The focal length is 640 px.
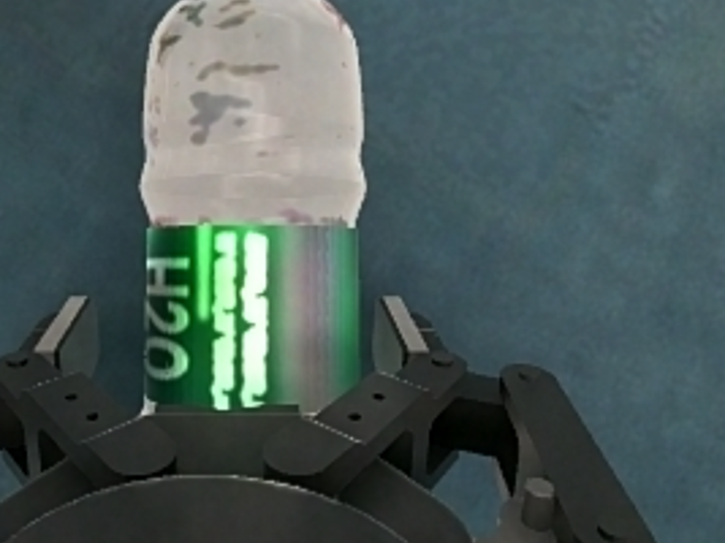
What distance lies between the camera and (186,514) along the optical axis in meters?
0.070

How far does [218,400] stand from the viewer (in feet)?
0.528

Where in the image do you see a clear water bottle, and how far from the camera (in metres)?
(232, 196), 0.158 metres

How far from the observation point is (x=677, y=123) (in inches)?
9.82

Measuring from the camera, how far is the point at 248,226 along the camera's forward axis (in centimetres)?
16.0

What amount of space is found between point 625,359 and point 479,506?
0.072 meters

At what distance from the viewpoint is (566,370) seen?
245 mm

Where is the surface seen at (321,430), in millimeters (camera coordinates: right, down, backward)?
(-9, 27, -117)

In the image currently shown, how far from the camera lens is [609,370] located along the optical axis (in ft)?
0.811

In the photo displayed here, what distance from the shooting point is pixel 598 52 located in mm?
244

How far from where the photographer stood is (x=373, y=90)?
231 mm

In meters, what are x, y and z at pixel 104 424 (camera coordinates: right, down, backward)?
(-0.049, 0.028, -0.116)

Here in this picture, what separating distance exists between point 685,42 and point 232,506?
9.64 inches
